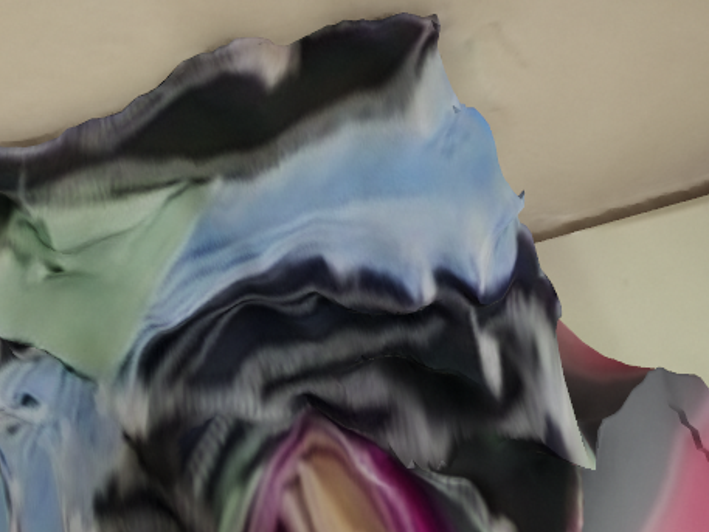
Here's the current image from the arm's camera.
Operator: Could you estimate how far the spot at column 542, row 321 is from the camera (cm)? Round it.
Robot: ~19 centimeters
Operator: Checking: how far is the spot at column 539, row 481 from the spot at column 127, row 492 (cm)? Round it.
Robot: ~10 centimeters
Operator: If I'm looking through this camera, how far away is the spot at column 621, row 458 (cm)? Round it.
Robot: ~17 centimeters
